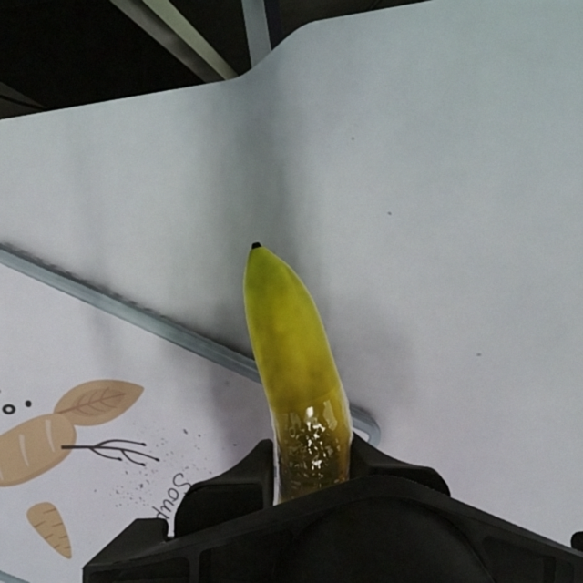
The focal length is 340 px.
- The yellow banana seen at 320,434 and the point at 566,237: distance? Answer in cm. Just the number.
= 21.3
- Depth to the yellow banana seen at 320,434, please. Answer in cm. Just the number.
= 13.9
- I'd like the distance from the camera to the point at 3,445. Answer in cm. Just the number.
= 22.8
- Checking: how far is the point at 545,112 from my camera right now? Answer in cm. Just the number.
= 21.4
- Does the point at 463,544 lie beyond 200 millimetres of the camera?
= No.
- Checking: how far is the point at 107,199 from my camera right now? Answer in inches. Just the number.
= 8.6
